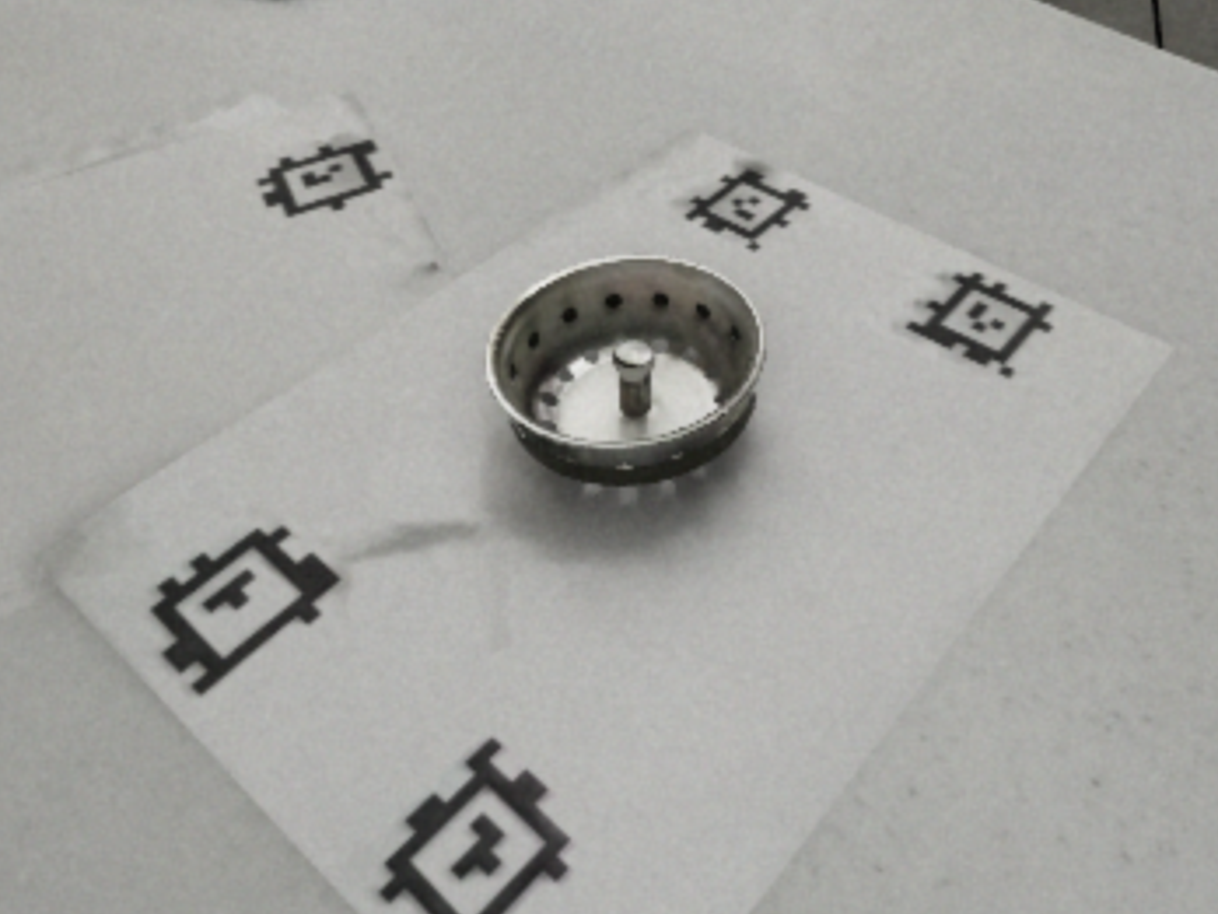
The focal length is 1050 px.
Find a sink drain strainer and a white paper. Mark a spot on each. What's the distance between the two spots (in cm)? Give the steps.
Sink drain strainer: pixel (607, 411), depth ≈ 32.4 cm
White paper: pixel (397, 639), depth ≈ 27.5 cm
Difference across the image ≈ 7.7 cm
Depth difference = 32.4 - 27.5 = 4.9 cm
Straight-line distance = √(difference across the image² + depth difference²) = √(7.7² + 4.9²) = 9.1 cm
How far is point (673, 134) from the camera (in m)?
0.44
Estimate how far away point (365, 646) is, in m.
0.27
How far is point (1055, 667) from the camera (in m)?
0.27
